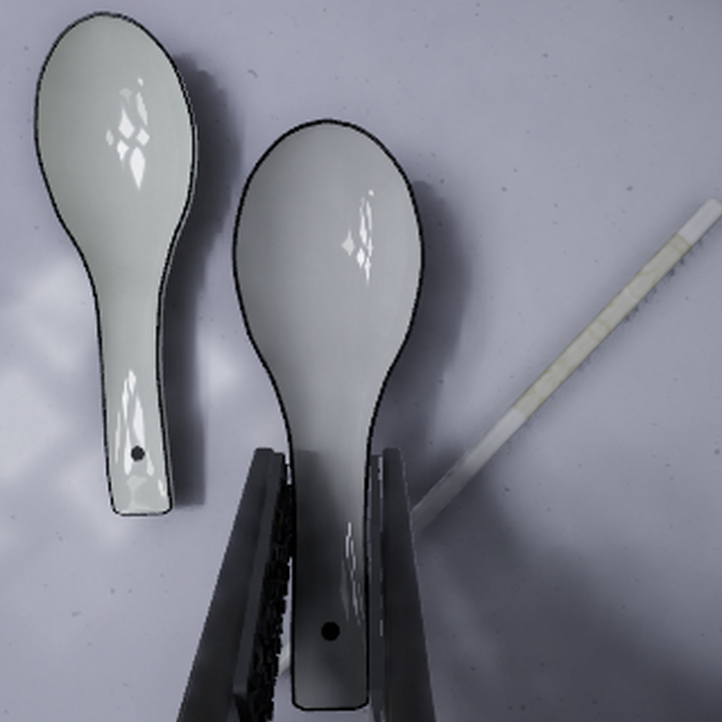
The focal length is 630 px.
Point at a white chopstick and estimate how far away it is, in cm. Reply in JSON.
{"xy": [458, 483], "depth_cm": 16.7}
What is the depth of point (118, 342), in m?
0.17
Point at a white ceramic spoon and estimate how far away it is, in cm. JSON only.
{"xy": [338, 279], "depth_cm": 15.4}
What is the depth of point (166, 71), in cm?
16.3
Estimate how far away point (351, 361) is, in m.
0.15
